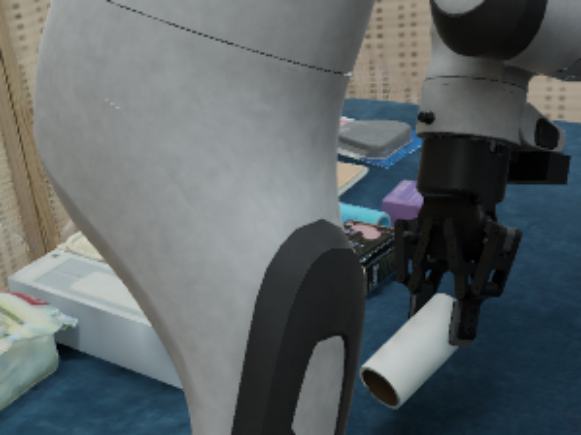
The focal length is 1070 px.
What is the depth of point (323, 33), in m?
0.346
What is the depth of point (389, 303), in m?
1.179
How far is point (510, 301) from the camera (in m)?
1.158
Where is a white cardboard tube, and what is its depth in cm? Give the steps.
Location: (432, 350)
Edge pixels: (373, 395), (450, 317)
Size in the image = √((450 − 373)² + (395 − 317)²) = 110 px
True size ≈ 9.3 cm
Distance from the camera = focal length × true size / size in the image = 1070 × 9.3 / 110 = 90.5 cm
